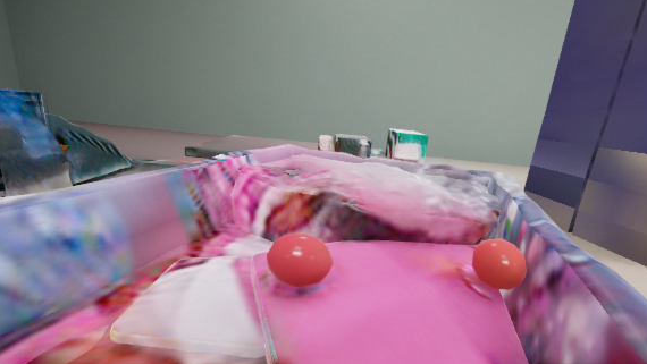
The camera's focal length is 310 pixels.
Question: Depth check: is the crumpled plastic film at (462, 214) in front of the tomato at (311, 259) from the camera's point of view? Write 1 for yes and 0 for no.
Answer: 0

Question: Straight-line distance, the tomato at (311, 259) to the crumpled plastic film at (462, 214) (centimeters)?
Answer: about 12.9 centimetres

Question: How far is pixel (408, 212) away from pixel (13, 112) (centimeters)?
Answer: about 142.7 centimetres

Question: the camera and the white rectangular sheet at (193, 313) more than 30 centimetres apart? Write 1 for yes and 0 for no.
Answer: 0

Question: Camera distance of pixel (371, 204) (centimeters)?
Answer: about 20.7 centimetres

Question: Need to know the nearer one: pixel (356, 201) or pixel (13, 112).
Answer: pixel (356, 201)

